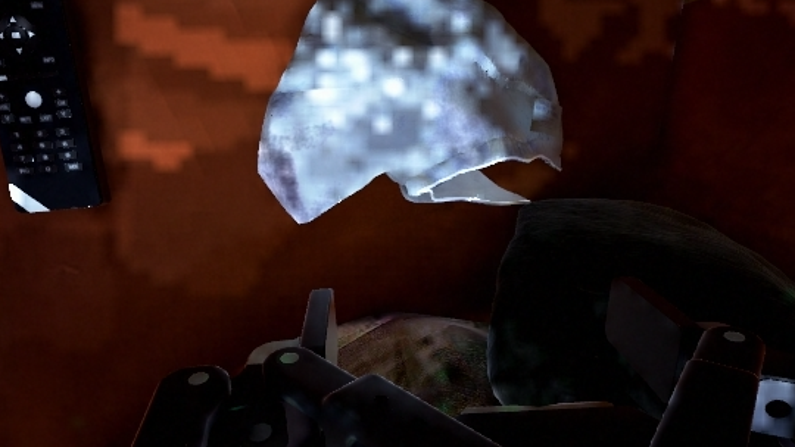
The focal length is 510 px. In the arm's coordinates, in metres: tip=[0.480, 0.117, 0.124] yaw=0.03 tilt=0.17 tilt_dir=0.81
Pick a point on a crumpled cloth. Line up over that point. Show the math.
Crumpled cloth: at (364, 108)
Spot straight below the gripper: (370, 210)
Error right in the image ≈ -0.012 m
Error up in the image ≈ 0.069 m
Image right, in the arm's axes = (cos(yaw), sin(yaw)) = (cos(0.03), sin(0.03)) = (1.000, 0.030)
Image up, in the arm's axes = (-sin(yaw), cos(yaw)) = (-0.030, 1.000)
Move = error right * image right + error up * image up = -0.012 * (1.000, 0.030) + 0.069 * (-0.030, 1.000) = (-0.014, 0.069) m
Target = tip + move = (0.480, 0.117) + (-0.014, 0.069) = (0.466, 0.186) m
Length of the move = sqrt((-0.014)^2 + 0.069^2) = 0.070 m
Lined up before the move (within 0.02 m)? 0.070 >= 0.02, so no
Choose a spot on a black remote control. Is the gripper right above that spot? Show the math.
Black remote control: at (40, 111)
Spot straight below the gripper: (370, 210)
Error right in the image ≈ -0.210 m
Error up in the image ≈ 0.076 m
Image right, in the arm's axes = (cos(yaw), sin(yaw)) = (cos(0.03), sin(0.03)) = (1.000, 0.030)
Image up, in the arm's axes = (-sin(yaw), cos(yaw)) = (-0.030, 1.000)
Move = error right * image right + error up * image up = -0.210 * (1.000, 0.030) + 0.076 * (-0.030, 1.000) = (-0.212, 0.070) m
Target = tip + move = (0.480, 0.117) + (-0.212, 0.070) = (0.268, 0.187) m
Length of the move = sqrt((-0.212)^2 + 0.070^2) = 0.223 m
Lined up (within 0.02 m)? 0.223 >= 0.02, so no
